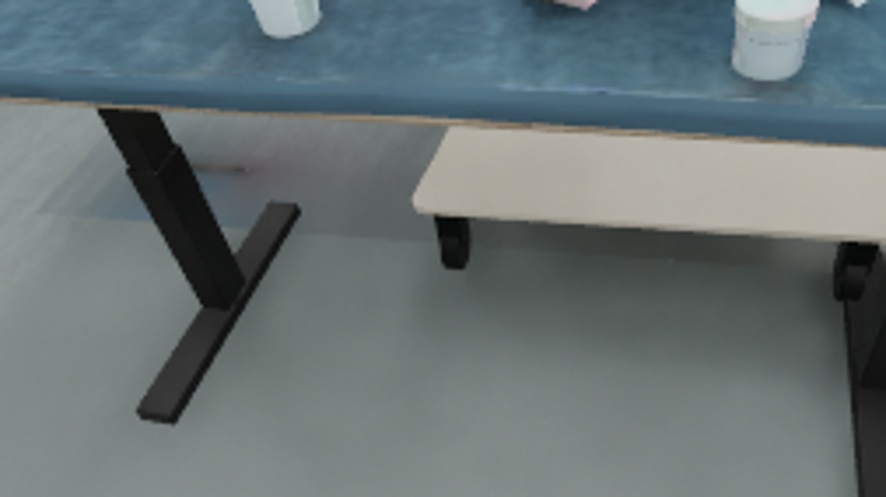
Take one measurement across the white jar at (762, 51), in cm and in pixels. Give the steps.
Physical size ≈ 4.9 cm
Opposite edges: (731, 50), (805, 53)
Size in pixels = √((805 - 731)² + (53 - 50)²) = 74 px
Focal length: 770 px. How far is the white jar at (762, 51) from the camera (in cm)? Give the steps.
Distance from the camera = focal length · physical size / size in pixels = 770 · 4.9 / 74 = 51.0 cm
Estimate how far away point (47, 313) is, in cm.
157.0
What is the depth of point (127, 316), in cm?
153.6
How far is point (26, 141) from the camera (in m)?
2.03
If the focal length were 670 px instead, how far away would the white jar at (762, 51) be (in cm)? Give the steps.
Distance from the camera = focal length · physical size / size in pixels = 670 · 4.9 / 74 = 44.4 cm
